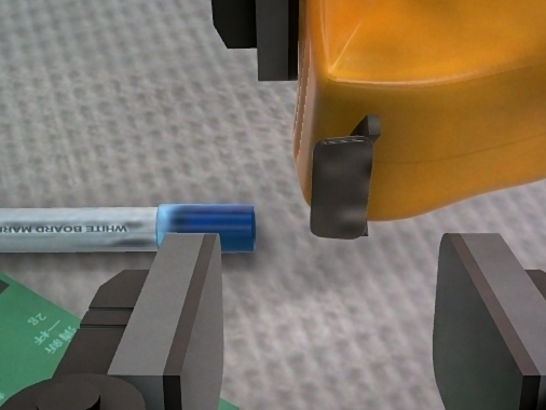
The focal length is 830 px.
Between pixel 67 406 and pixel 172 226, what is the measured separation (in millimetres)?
210

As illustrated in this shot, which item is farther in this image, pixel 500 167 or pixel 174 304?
pixel 500 167

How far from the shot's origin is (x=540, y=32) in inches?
4.08

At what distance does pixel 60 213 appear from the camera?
0.28 meters

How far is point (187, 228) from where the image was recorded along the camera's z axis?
27.5cm

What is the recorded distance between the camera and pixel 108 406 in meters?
0.07

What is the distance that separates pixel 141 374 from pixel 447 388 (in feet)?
0.15

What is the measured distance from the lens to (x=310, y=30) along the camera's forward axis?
10.5cm

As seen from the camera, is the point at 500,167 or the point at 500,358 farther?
the point at 500,167

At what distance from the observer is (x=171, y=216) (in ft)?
0.91

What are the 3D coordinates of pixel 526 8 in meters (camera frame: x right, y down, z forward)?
(0.032, -0.025, 0.104)

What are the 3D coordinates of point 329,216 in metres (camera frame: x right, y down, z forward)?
(0.008, 0.002, 0.110)

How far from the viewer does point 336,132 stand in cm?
10.6

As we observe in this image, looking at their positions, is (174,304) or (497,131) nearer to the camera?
(174,304)

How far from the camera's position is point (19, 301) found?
0.27 meters

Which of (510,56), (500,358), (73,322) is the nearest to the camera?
(500,358)

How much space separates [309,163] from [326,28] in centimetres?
2.0

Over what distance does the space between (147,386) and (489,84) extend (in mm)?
55

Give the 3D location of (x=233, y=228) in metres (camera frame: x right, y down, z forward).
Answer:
(-0.013, 0.008, 0.274)

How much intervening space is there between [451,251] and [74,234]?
19.5 cm

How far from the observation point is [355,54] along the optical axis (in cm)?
10.0

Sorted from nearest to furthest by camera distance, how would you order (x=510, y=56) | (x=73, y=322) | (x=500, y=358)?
(x=500, y=358) < (x=510, y=56) < (x=73, y=322)

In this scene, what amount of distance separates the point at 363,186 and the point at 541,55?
27mm
